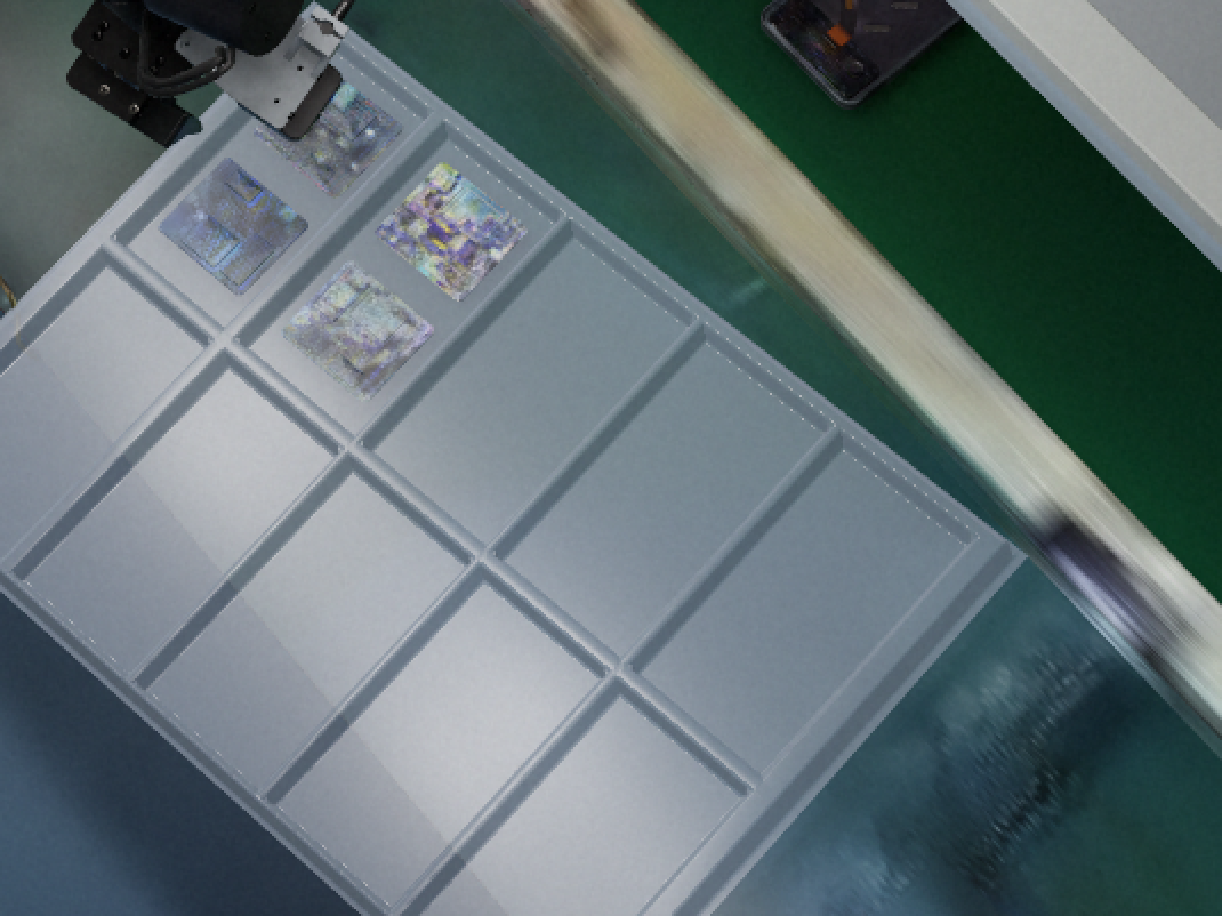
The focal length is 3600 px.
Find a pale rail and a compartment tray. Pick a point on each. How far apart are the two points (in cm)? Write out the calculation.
Pale rail: pixel (704, 117), depth: about 200.3 cm
Compartment tray: pixel (457, 547), depth: about 191.0 cm
Gap across the image: about 27.2 cm
Depth gap = 200.3 - 191.0 = 9.3 cm
Total distance = sqrt(gap across the image^2 + depth gap^2) = sqrt(27.2^2 + 9.3^2) = 28.7 cm
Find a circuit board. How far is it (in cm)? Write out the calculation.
Pixel: (330, 325)
Opposite edges: (314, 295), (401, 367)
Apparent size = sqrt((401 - 314)^2 + (367 - 295)^2) = 113 px
Real size: about 6.6 cm
Depth = focal length * real size / apparent size = 3600 * 6.6 / 113 = 210.3 cm
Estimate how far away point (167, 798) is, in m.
2.755
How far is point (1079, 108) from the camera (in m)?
1.457
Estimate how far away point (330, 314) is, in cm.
198.3
